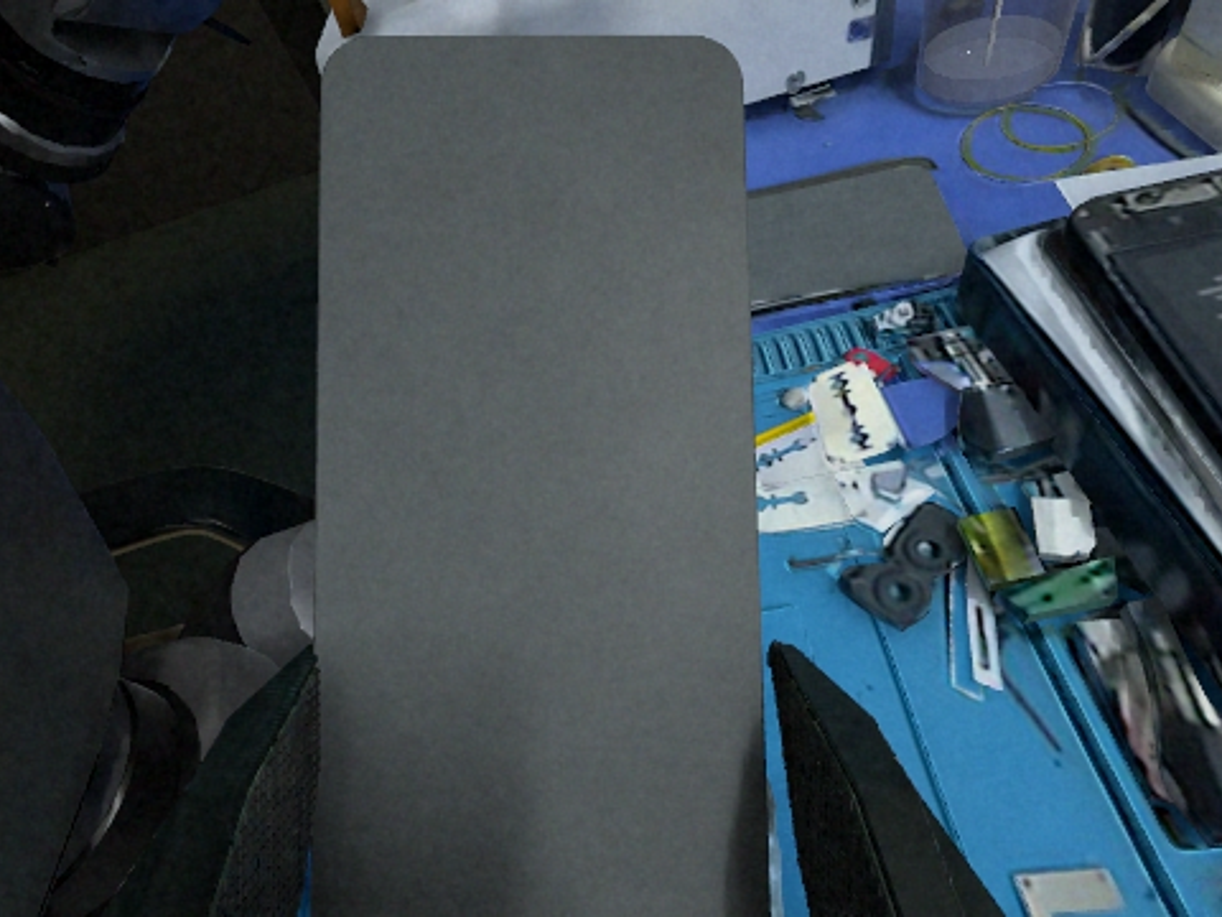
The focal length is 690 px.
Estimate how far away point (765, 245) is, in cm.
29.5
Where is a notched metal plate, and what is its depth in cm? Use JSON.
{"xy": [1085, 890], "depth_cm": 15.3}
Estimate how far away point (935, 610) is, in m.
0.197
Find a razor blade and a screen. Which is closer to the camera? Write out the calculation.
Razor blade: pixel (841, 408), depth ≈ 23.7 cm
Screen: pixel (459, 243), depth ≈ 11.1 cm
Comparison: 11.1 < 23.7
Answer: screen
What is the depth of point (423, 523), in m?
0.108
